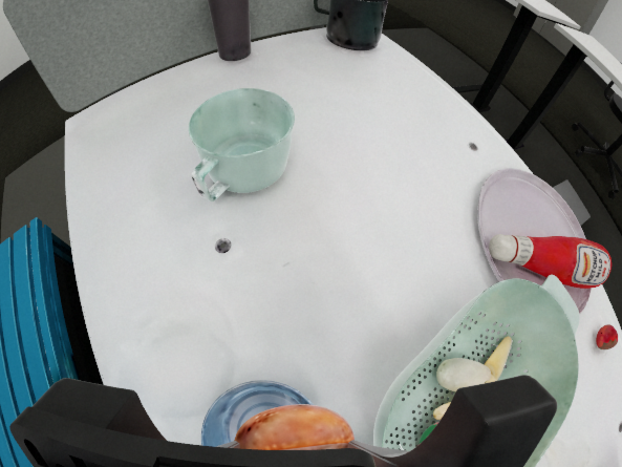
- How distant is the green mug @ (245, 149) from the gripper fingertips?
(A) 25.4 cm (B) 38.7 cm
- B
